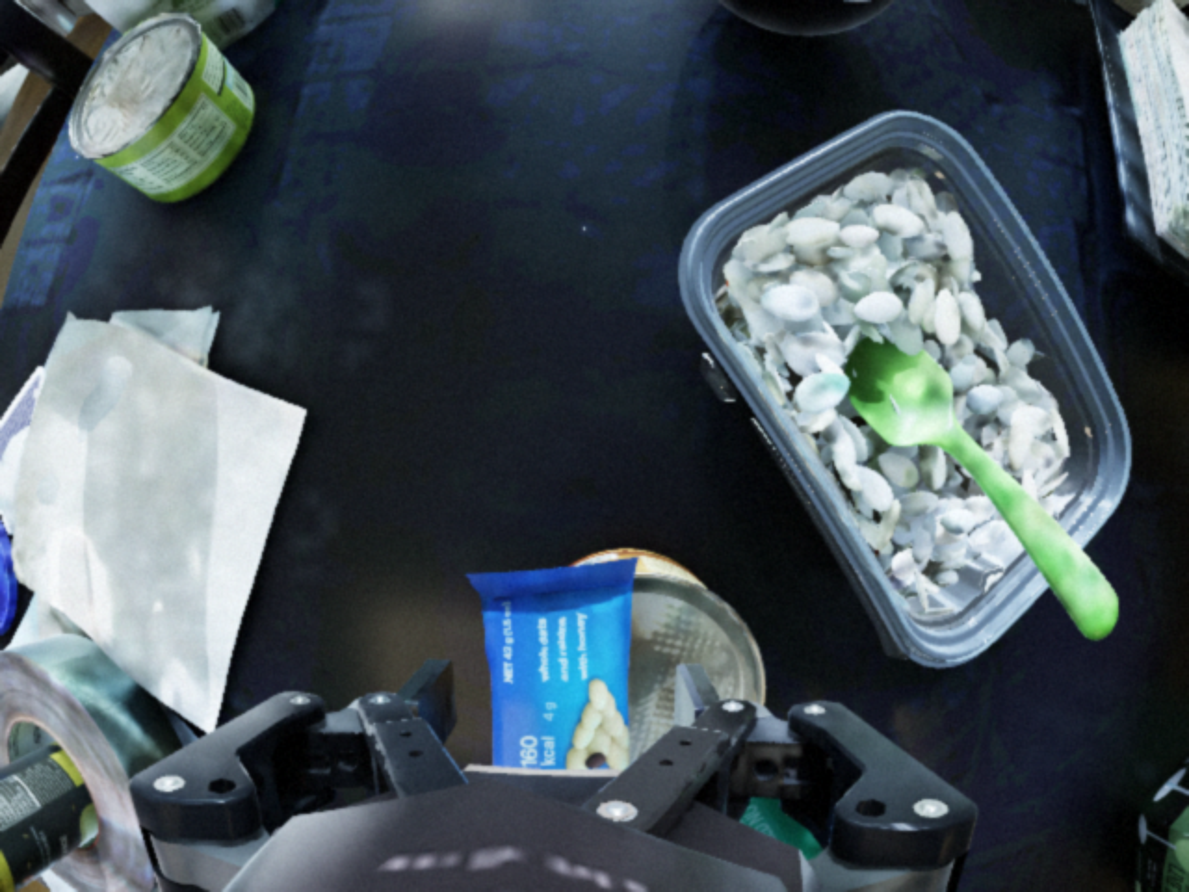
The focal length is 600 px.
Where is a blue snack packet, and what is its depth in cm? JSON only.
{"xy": [543, 642], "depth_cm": 17.1}
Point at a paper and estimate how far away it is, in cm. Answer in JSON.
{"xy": [171, 543], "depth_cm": 22.9}
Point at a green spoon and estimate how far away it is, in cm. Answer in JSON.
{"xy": [1098, 608], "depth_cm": 16.3}
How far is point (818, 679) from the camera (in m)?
0.242
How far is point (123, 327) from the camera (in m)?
0.231
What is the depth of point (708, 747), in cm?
9.7
